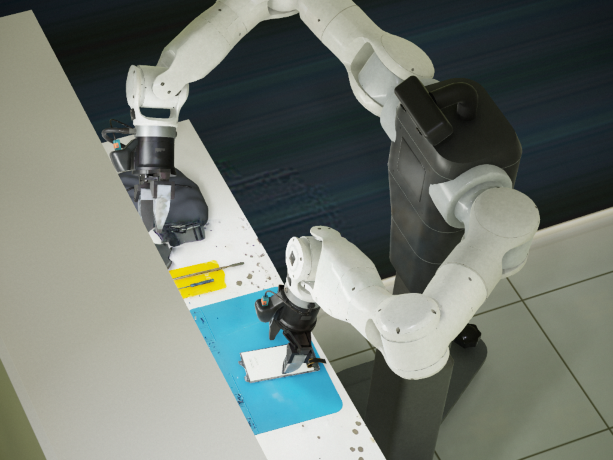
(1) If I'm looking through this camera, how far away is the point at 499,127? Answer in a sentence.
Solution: It's 3.35 metres away.
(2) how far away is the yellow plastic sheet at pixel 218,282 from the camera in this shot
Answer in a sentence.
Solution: It's roughly 3.68 metres from the lens.
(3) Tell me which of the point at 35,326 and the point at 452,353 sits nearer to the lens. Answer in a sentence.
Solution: I'd say the point at 35,326.
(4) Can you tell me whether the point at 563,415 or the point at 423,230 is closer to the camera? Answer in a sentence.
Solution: It looks like the point at 423,230 is nearer.
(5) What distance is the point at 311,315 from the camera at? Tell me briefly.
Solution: 3.44 metres, roughly.
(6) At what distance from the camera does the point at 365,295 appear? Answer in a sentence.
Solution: I'd say 3.19 metres.
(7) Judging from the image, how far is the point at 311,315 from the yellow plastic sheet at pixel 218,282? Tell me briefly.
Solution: Around 0.30 metres.
